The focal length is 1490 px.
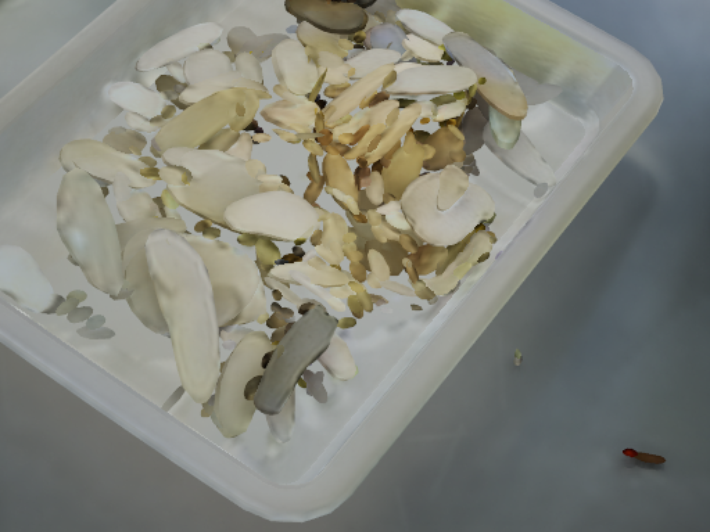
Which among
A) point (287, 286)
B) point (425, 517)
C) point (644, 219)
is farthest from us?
point (644, 219)

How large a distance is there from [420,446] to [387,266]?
0.070 m

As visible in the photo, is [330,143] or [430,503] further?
[330,143]

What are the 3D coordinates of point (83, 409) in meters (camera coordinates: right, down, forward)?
(-0.099, 0.052, 0.546)

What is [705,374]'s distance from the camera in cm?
57.4

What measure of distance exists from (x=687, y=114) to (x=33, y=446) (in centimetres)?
31.3

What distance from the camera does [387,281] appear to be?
567mm

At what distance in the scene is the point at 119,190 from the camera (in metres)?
0.579

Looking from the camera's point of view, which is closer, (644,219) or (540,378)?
(540,378)

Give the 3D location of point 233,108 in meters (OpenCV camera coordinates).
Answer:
(-0.048, -0.063, 0.595)

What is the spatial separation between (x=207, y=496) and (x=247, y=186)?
4.82 inches

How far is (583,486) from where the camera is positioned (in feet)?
1.781

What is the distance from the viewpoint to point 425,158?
0.589 m

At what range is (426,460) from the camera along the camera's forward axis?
54.4cm

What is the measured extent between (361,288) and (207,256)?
0.194ft

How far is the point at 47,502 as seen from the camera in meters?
0.524

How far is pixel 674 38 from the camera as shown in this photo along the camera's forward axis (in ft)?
2.219
